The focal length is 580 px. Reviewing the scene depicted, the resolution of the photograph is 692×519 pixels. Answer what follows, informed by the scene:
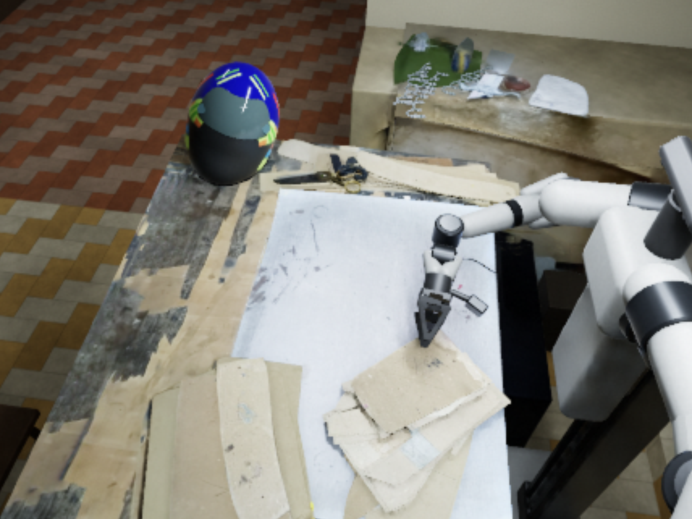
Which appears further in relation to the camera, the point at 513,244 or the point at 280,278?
the point at 513,244

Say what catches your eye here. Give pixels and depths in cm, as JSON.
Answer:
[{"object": "colorful helmet", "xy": [233, 104], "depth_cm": 147.5}, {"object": "large tan sheet", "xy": [286, 426], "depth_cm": 113.0}, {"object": "folded white cloth", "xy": [555, 94], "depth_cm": 181.8}]

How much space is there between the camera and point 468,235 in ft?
4.221

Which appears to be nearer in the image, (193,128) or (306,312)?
(306,312)

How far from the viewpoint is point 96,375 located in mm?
1204

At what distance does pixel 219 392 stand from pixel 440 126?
1.175m

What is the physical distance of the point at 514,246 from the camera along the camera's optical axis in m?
2.167

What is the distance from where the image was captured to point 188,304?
1338mm

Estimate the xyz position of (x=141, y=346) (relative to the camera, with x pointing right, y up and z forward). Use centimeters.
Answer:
(-44.2, -18.9, 125.6)

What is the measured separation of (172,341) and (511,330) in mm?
1119

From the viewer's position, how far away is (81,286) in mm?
2529

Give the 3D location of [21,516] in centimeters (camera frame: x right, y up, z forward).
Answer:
(-56.6, -44.9, 101.0)

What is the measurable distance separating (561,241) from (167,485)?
1.693 m

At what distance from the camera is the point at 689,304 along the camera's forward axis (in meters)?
0.703

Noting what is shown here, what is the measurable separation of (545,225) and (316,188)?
24.52 inches

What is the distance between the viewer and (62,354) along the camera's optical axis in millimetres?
2293

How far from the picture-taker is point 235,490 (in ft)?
3.380

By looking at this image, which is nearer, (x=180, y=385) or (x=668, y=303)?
(x=668, y=303)
